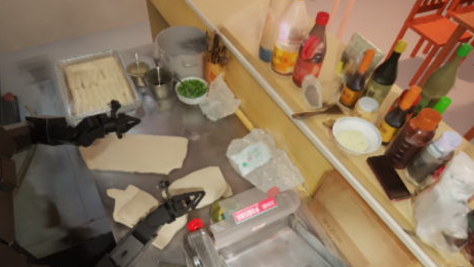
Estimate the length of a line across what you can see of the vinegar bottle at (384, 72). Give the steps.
Actual size ≈ 7.6 cm
Edges: (376, 67), (396, 79)
Size in pixels = √((396 − 376)² + (79 − 67)²) = 23 px
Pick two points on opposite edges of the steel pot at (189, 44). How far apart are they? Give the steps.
Actual size ≈ 25.0 cm
Edges: (158, 52), (206, 52)
Size in pixels = 206 − 158 = 48 px
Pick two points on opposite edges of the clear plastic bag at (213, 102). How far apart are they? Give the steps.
Actual size ≈ 17.7 cm
Edges: (202, 111), (230, 90)
Size in pixels = √((230 − 202)² + (111 − 90)²) = 35 px
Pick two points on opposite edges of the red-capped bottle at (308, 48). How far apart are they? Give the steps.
Actual size ≈ 10.1 cm
Edges: (299, 46), (325, 54)
Size in pixels = √((325 − 299)² + (54 − 46)²) = 27 px
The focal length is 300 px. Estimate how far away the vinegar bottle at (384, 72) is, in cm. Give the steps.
Distance = focal length × actual size / size in pixels = 300 × 7.6 / 23 = 99.1 cm
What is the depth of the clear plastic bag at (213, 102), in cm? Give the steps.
Distance = focal length × actual size / size in pixels = 300 × 17.7 / 35 = 151.7 cm
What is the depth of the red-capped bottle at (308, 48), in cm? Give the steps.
Distance = focal length × actual size / size in pixels = 300 × 10.1 / 27 = 112.2 cm
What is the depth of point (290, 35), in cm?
116.9
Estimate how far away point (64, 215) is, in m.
2.076
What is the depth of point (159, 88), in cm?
156.6
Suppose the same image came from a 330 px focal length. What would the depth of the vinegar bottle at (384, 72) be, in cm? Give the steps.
Distance = focal length × actual size / size in pixels = 330 × 7.6 / 23 = 109.0 cm
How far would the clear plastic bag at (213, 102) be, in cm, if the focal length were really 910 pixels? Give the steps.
Distance = focal length × actual size / size in pixels = 910 × 17.7 / 35 = 460.2 cm
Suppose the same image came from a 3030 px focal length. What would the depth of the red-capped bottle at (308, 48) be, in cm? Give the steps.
Distance = focal length × actual size / size in pixels = 3030 × 10.1 / 27 = 1133.4 cm
